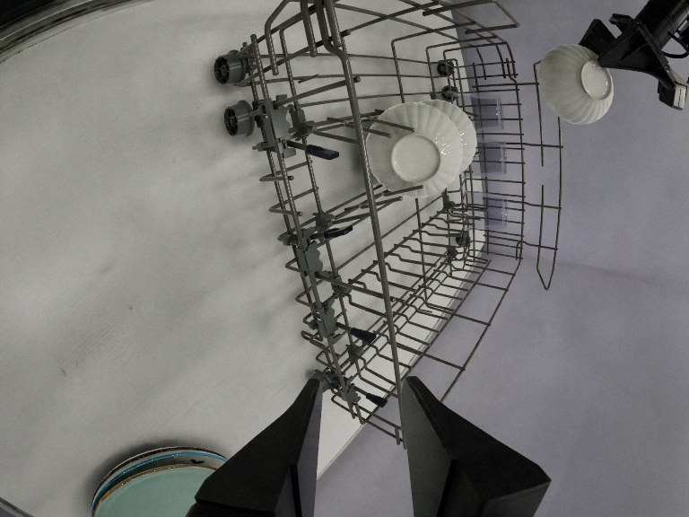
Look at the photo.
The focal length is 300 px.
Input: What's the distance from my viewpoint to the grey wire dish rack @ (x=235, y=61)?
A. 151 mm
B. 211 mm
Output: B
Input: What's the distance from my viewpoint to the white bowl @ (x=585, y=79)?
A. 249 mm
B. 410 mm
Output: A
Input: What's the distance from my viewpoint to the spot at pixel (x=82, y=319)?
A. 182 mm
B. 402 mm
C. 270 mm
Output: A
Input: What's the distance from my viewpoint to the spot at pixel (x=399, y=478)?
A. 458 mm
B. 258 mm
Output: A
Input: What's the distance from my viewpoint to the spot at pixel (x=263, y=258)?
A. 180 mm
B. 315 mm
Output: B
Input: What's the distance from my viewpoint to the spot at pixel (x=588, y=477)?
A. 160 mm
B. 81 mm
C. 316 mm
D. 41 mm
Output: C
